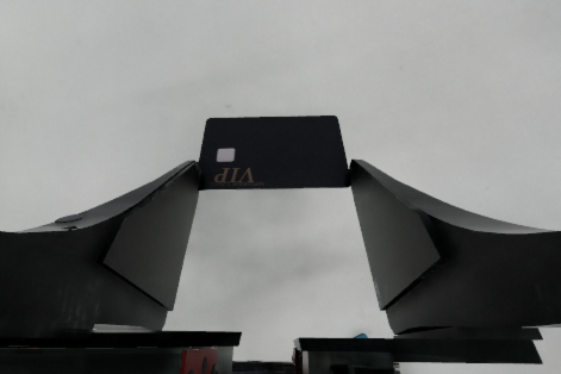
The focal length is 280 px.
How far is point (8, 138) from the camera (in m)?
0.280
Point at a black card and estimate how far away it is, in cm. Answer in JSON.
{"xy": [309, 145], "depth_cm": 16.8}
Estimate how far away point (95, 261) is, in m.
0.073
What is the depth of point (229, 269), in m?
0.246
